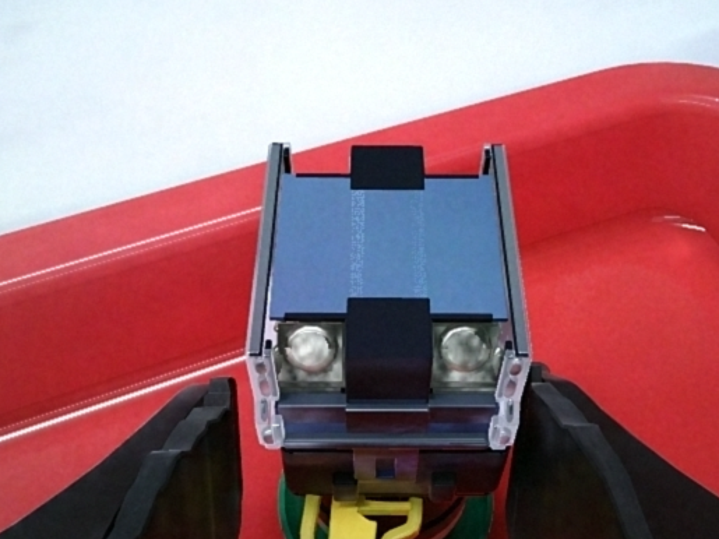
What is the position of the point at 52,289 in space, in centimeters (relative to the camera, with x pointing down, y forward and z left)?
(0.4, 15.4, 5.5)

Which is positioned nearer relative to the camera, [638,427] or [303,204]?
[303,204]

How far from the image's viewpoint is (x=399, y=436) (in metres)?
0.095

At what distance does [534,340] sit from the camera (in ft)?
0.583

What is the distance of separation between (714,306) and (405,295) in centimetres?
11.8

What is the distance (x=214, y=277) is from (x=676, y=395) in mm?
95

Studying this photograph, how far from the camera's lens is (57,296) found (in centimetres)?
15.5

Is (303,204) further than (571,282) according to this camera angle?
No

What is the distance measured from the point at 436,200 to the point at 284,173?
0.060ft

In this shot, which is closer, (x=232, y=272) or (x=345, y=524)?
(x=345, y=524)

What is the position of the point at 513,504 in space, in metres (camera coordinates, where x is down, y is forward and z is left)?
(0.032, 0.115, -0.021)

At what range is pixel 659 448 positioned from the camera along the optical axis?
0.163 m

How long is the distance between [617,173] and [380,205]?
0.106 m

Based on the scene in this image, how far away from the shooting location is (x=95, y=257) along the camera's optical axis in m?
0.155

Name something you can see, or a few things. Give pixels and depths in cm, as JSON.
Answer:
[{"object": "green button", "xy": [398, 478], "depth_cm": 10.6}]

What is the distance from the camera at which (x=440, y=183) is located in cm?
9.9

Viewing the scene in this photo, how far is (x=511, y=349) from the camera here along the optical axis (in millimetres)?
85

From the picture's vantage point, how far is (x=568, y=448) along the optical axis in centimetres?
8.8
